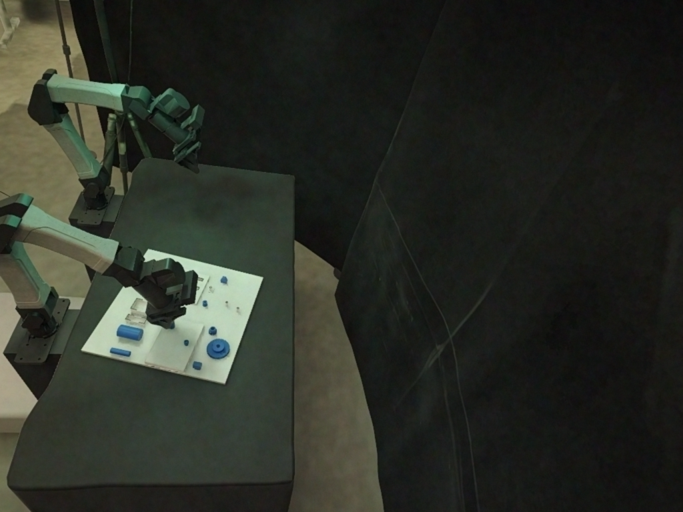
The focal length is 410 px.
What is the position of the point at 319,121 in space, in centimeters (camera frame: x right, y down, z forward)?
(-10.0, -62.6, 191.8)

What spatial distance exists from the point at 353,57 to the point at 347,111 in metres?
0.224

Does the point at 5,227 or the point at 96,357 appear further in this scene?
the point at 96,357

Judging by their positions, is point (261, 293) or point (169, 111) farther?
point (261, 293)

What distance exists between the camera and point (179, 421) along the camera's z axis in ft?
3.368

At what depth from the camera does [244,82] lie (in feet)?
6.402

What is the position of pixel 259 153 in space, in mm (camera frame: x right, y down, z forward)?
(-431, -544, 2184)

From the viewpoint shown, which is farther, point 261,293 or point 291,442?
point 261,293

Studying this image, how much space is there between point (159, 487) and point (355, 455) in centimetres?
103.4

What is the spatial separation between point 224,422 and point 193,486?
0.153 m

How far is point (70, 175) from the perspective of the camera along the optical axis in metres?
2.533

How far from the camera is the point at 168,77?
212.0 cm

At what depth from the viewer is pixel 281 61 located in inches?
71.05

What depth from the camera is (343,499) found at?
166.3 centimetres

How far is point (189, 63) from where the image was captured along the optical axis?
6.660ft

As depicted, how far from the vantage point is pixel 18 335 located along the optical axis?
108.3 cm

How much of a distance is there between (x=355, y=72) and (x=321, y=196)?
700 mm
